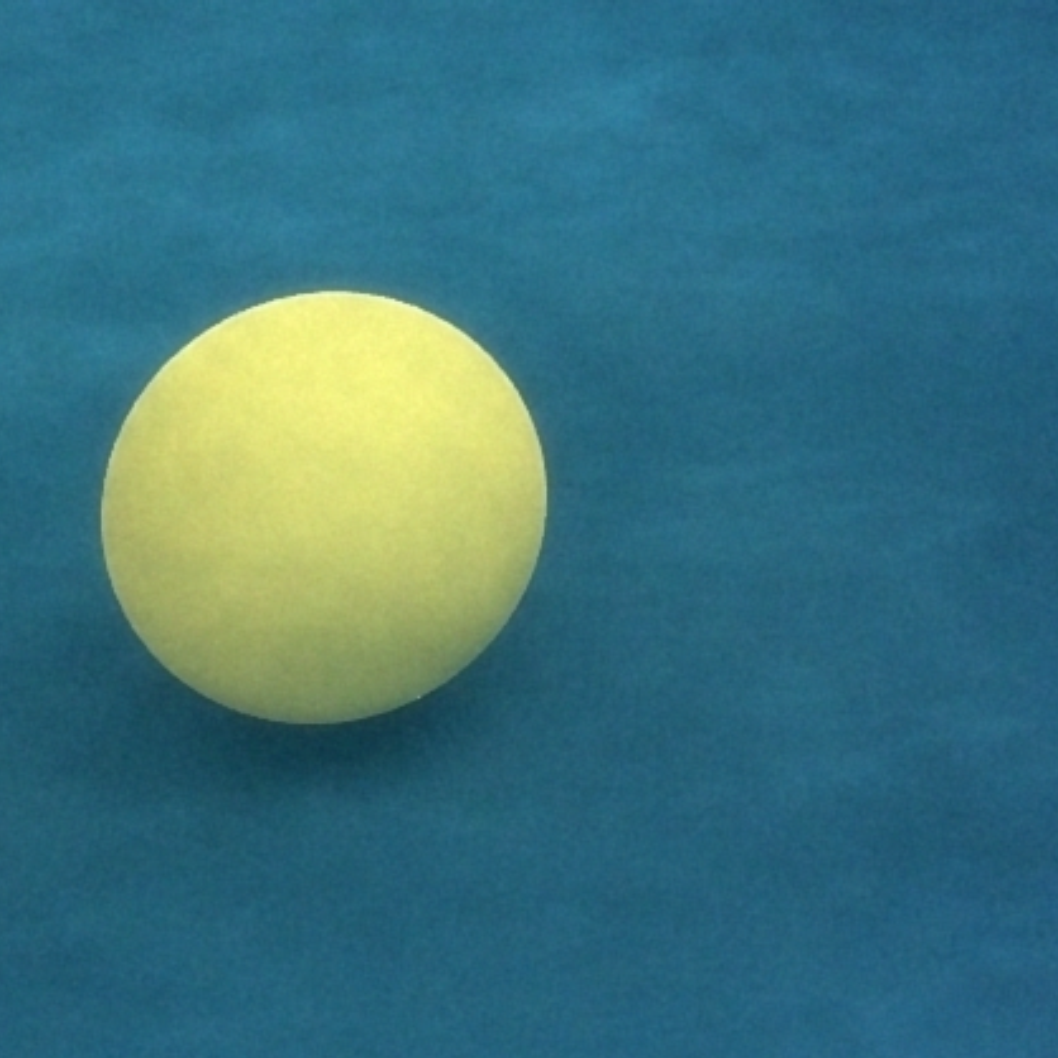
Operator: Planning a pinch grasp on the small yellow ball near (299, 487): how wide is it in centimeters?
Robot: 5.0 cm.
Operator: Distance of the small yellow ball near (299, 487) from the lens in centimeters?
Robot: 44.3 cm.
